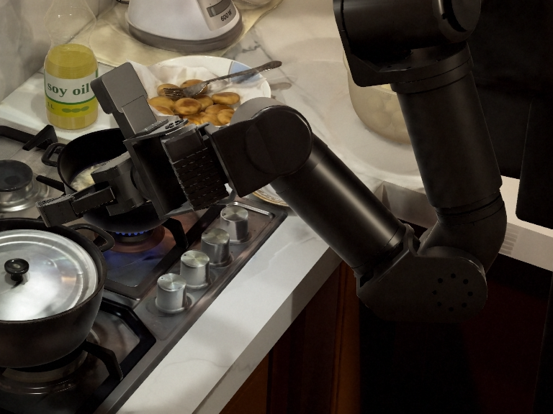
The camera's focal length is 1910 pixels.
I want to know how far the white serving plate @ (x=215, y=67) is from the camera. [m] Answer: Roughly 2.9 meters.
If I'm looking through this camera, how far away is the burner knob @ (x=168, y=299) in m? Answer: Roughly 2.5 meters.
Would you say the surface at (x=184, y=364) lies more than 1.3 meters from where the camera is? Reply YES or NO. Answer: YES.
Depth reading at the yellow cooking oil bottle @ (x=60, y=72) in m? Answer: Roughly 2.8 meters.
What is the depth value of the steel gas hob @ (x=259, y=211) in m? Answer: Roughly 2.7 meters.
Looking at this photo, is the metal fork @ (x=192, y=90) farther from the camera than the pan support @ (x=99, y=395)? Reply YES or NO. Answer: YES.
